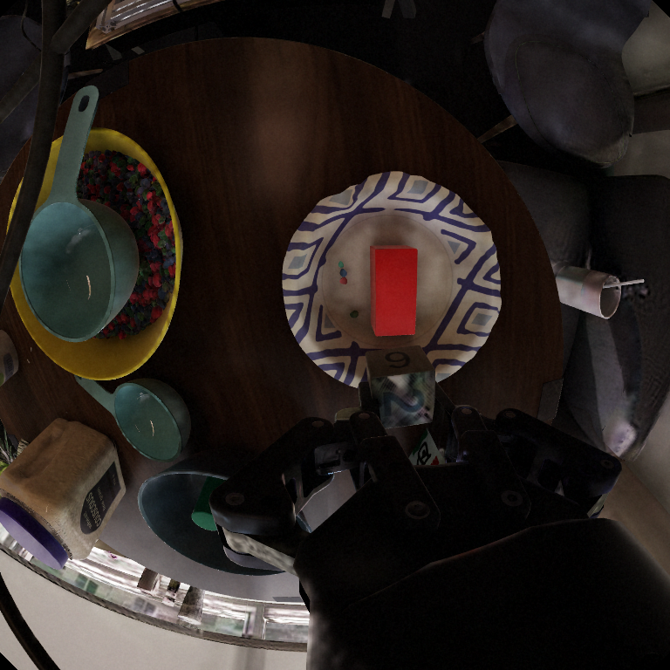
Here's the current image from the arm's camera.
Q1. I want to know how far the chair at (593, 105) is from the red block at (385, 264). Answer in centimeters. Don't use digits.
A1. One hundred fifteen centimetres

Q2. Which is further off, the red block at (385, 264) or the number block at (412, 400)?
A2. The red block

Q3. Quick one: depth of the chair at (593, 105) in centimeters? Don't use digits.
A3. Sixty centimetres

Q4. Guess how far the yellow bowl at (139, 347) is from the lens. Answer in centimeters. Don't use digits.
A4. Twenty centimetres

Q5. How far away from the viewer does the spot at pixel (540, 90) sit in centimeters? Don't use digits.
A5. Sixty centimetres

